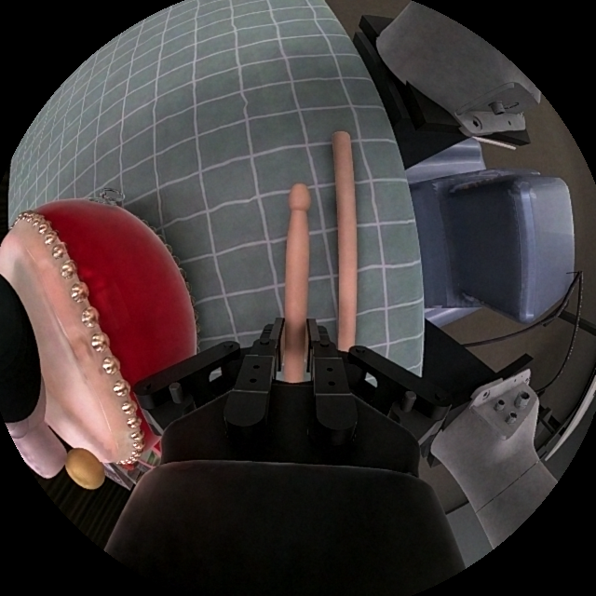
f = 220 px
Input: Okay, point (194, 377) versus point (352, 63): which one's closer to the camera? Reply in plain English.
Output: It looks like point (194, 377) is nearer.
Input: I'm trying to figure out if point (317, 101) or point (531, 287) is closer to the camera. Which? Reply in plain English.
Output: Point (317, 101) is in front.
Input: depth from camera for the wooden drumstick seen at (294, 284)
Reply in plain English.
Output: About 0.137m from the camera.
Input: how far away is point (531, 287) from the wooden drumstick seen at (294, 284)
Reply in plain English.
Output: Around 0.300m, point to point.
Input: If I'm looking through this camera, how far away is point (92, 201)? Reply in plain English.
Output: Point (92, 201) sits about 0.096m away.
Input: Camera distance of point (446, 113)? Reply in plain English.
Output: I'd say 0.121m.
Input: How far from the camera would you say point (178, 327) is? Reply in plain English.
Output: About 0.132m.
